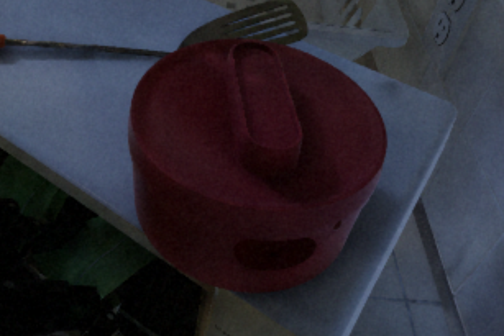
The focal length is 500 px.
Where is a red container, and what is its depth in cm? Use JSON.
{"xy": [222, 158], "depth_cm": 21.5}
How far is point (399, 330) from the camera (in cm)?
44.3
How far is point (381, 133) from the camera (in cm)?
23.0
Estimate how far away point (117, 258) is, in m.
0.32
